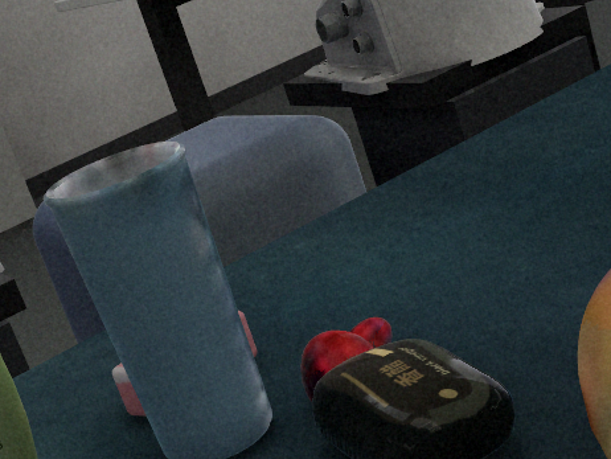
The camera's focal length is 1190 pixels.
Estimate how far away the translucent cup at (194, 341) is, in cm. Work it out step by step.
True size ~ 12.5 cm
Endpoints: (106, 157), (245, 449)
Size in the image = sqrt((245 - 106)**2 + (449 - 157)**2) = 323 px
Depth = focal length * true size / size in the image = 1190 * 12.5 / 323 = 46.1 cm
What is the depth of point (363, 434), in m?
0.396
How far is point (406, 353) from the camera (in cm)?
42.5
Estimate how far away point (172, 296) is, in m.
0.432
